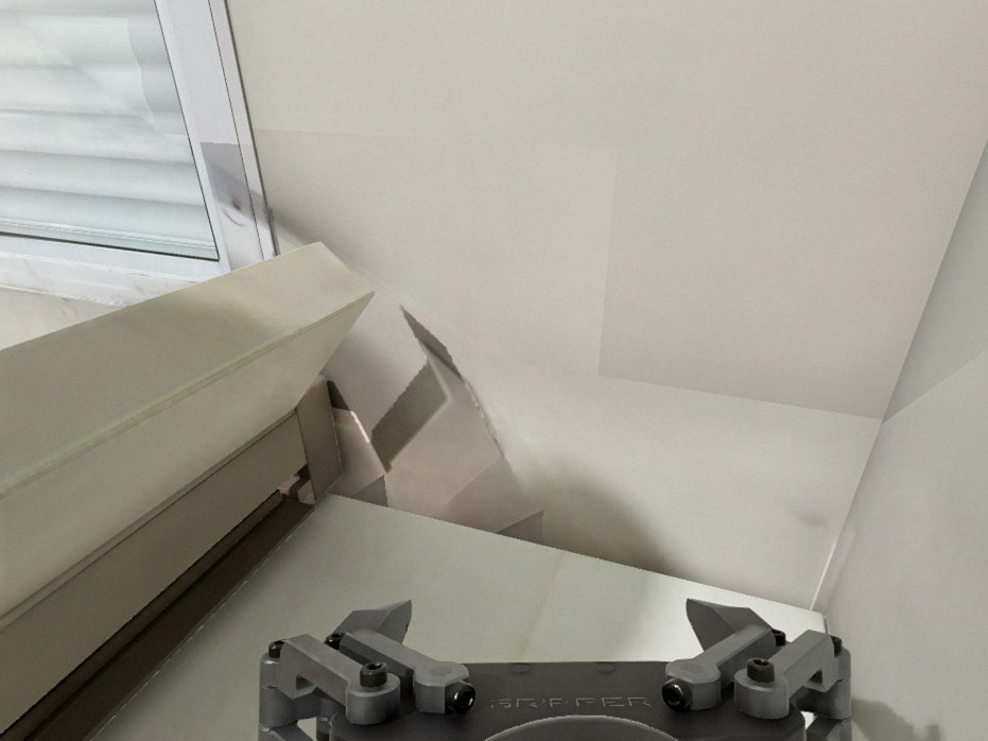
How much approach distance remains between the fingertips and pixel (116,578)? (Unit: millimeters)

162

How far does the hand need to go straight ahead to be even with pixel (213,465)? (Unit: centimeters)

23

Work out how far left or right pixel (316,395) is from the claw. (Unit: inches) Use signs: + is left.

+9

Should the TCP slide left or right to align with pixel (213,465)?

left

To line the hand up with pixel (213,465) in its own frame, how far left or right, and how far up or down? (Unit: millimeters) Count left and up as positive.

+259, +39

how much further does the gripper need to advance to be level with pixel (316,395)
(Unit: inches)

13

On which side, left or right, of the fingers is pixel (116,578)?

left

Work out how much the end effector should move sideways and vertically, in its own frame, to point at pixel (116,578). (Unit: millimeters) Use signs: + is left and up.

+286, -32

